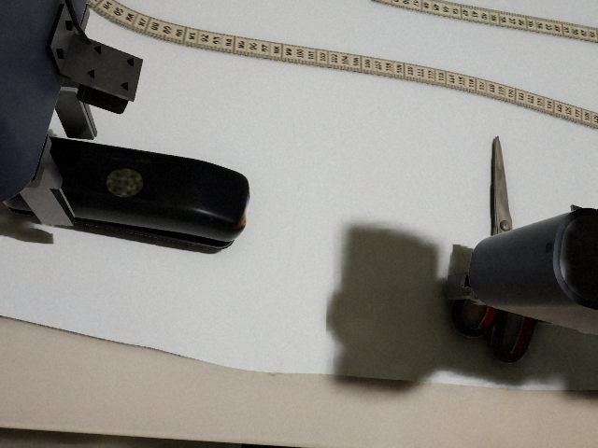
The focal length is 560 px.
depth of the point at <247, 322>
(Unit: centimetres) 40.1 cm.
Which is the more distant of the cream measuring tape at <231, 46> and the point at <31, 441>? The point at <31, 441>.
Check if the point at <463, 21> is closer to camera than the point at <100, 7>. Nope.
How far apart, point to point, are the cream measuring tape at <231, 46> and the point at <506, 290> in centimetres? 29.2 cm.
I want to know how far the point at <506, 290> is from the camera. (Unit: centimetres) 30.2 cm.
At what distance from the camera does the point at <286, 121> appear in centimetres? 45.2 cm.
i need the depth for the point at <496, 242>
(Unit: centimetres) 31.7 cm.
